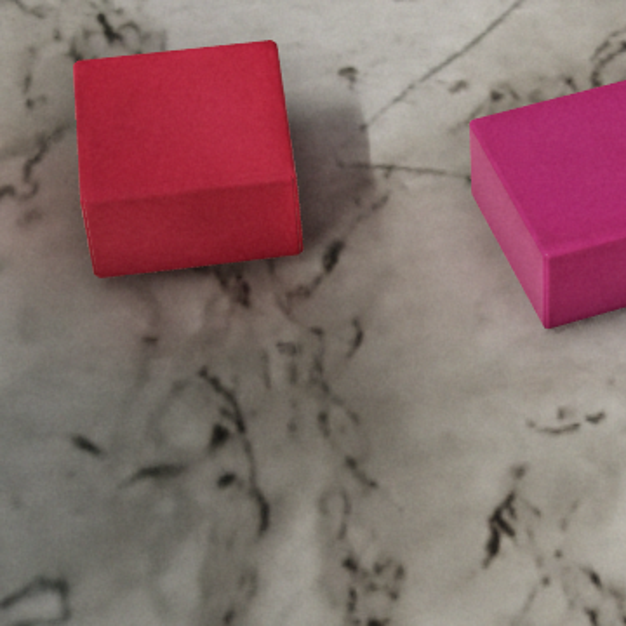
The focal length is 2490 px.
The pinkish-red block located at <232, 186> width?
2.9 centimetres
